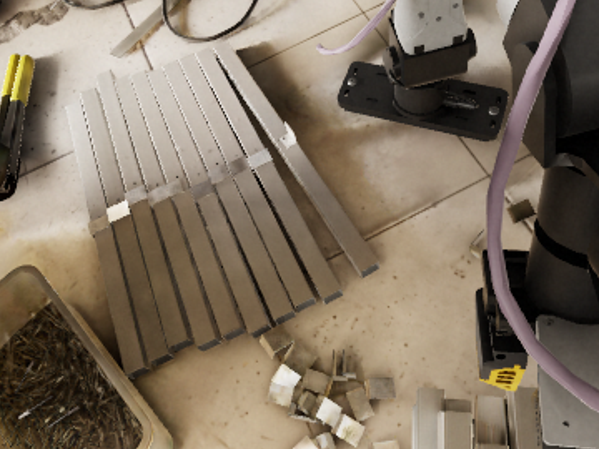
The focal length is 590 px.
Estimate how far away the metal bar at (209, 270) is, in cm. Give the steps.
Physical size ≈ 18.1 cm
Opposite edges: (182, 193), (234, 337)
Size in pixels = √((234 - 182)² + (337 - 193)²) = 153 px
Distance = focal length · physical size / size in pixels = 590 · 18.1 / 153 = 69.8 cm
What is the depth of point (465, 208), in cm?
66.0
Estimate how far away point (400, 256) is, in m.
0.644
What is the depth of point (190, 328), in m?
0.619
